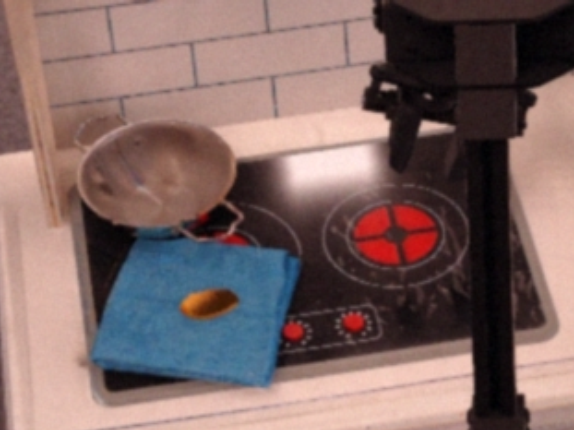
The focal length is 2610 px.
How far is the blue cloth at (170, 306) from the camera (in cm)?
161.3
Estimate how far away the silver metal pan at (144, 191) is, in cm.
163.3
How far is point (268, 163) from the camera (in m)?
1.673
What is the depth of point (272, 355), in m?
1.549
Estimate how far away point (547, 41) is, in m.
1.192
